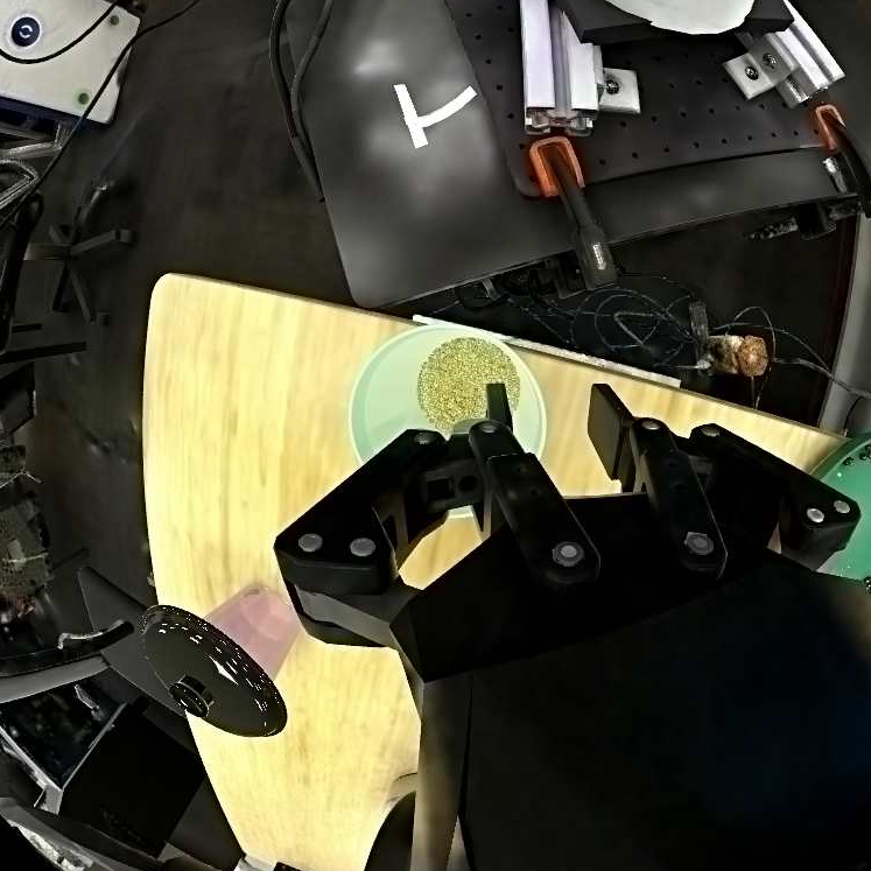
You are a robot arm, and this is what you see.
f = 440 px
**Does the hand's line of travel pass the mint green cup located at [380, 418] at a distance of 0.038 meters or less?**
no

**teleop check: sideways distance from claw to pixel [862, 182]?**
right: 0.283 meters

**alignment move for pixel [250, 335]?**
left: 0.171 meters / up: 0.006 meters

**what depth is the mint green cup located at [380, 418] at**
0.193 meters

**Forward distance along the tool axis, fingertips to pixel [862, 182]?**
0.112 meters

**if the hand moves 0.07 meters straight ahead, does it still fall short of pixel [250, 335]**
yes

